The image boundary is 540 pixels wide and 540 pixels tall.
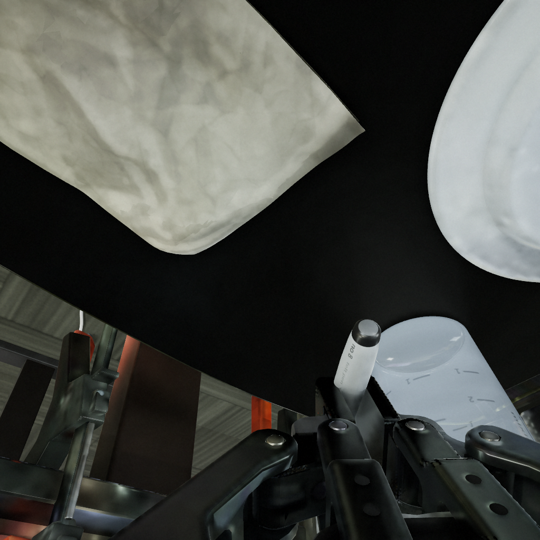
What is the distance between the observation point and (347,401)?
0.154 m

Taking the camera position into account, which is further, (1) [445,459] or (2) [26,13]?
(2) [26,13]

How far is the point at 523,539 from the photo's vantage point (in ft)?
0.244

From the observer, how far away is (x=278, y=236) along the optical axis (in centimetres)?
22.2

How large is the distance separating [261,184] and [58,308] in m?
1.272

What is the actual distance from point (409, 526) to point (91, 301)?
0.708 ft

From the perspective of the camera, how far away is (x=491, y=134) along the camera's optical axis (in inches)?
7.11

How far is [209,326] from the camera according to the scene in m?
0.271

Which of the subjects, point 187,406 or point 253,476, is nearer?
point 253,476

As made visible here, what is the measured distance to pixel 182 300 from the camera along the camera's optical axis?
0.254 metres

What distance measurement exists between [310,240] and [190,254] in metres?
0.065

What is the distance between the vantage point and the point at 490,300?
0.262 m

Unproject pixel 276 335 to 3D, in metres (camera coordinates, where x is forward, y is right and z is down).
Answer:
(0.279, 0.004, 0.043)

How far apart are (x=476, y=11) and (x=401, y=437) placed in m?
0.149

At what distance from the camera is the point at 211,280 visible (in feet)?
0.797

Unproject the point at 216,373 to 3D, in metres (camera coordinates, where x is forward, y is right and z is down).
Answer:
(0.308, -0.039, 0.074)

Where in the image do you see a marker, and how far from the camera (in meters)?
(360, 365), 0.137 meters

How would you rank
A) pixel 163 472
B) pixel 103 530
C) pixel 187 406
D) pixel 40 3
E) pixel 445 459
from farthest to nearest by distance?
1. pixel 187 406
2. pixel 163 472
3. pixel 103 530
4. pixel 40 3
5. pixel 445 459
